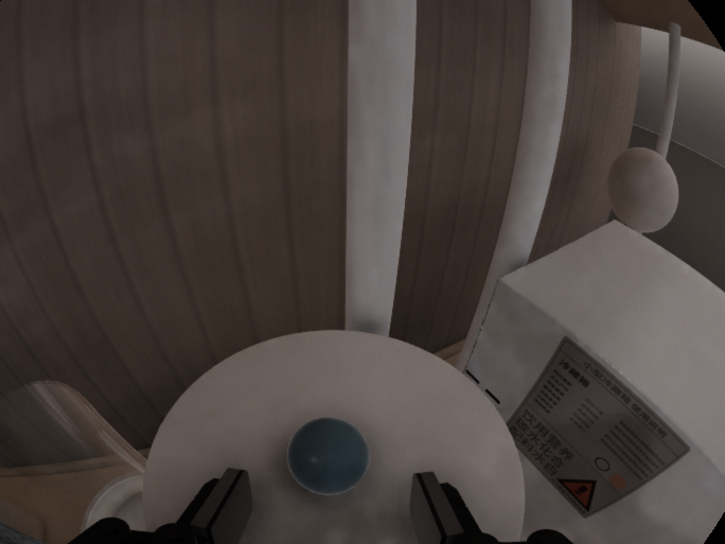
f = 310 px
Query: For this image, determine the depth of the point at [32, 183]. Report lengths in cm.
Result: That's 17.3 cm.
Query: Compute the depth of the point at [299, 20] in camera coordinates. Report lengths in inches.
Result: 9.4 in, roughly.
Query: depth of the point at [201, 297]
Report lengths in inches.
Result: 13.8 in from the camera.
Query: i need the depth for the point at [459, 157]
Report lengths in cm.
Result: 43.7 cm, roughly.
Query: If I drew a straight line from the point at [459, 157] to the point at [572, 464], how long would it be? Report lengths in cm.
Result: Around 42.4 cm.
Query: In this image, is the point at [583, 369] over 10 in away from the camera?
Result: No
